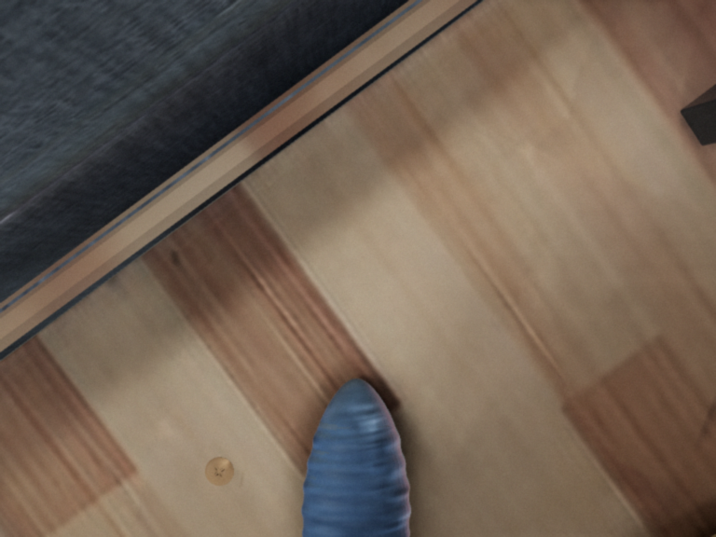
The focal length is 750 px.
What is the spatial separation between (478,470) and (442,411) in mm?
17

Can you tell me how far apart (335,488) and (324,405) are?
22mm

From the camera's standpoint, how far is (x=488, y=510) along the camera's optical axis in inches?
7.22

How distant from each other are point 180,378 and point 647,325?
11.4 centimetres

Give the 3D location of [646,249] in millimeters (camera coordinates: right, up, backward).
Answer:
(70, 5, -182)

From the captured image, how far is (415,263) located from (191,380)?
61 millimetres

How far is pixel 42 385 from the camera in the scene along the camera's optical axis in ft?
0.597

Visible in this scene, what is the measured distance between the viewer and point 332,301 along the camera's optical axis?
18.2 cm

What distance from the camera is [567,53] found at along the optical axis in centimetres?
18.0

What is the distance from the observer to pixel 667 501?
0.184 metres

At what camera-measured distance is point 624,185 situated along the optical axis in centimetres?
18.1

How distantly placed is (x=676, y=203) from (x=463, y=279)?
0.179 ft

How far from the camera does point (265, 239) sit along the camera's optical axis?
0.181 meters

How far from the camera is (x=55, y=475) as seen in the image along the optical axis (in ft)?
0.599

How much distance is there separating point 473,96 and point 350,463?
9.1 cm

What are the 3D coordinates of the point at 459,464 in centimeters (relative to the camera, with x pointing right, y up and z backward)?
(2.5, -4.8, -18.3)

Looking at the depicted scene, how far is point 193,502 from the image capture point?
18.3cm

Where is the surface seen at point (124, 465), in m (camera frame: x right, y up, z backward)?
(-0.057, -0.048, -0.183)
